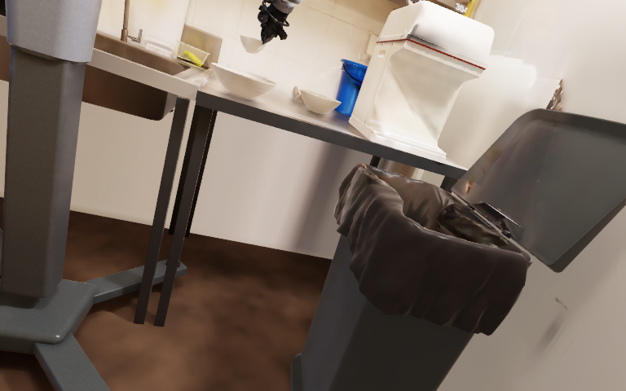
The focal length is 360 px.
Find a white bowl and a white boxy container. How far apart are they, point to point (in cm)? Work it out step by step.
White bowl: pixel (311, 101), depth ≈ 137.9 cm
White boxy container: pixel (416, 98), depth ≈ 124.8 cm
Difference in the image plane ≈ 36.5 cm
Depth difference = 137.9 − 124.8 = 13.1 cm
Straight-line distance = √(difference in the image plane² + depth difference²) = √(36.5² + 13.1²) = 38.8 cm
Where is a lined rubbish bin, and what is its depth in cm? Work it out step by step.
Position in the image: (573, 178)
Edges: (503, 233), (610, 120)
Apparent span = √((610 − 503)² + (233 − 120)²) = 156 px
Real span ≈ 37.0 cm
Depth = focal length × real span ÷ apparent span = 360 × 37.0 ÷ 156 = 85.4 cm
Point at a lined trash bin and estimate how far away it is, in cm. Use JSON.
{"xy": [406, 254], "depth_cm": 73.7}
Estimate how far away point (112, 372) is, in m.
1.112
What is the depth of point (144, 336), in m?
1.274
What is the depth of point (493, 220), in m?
0.968
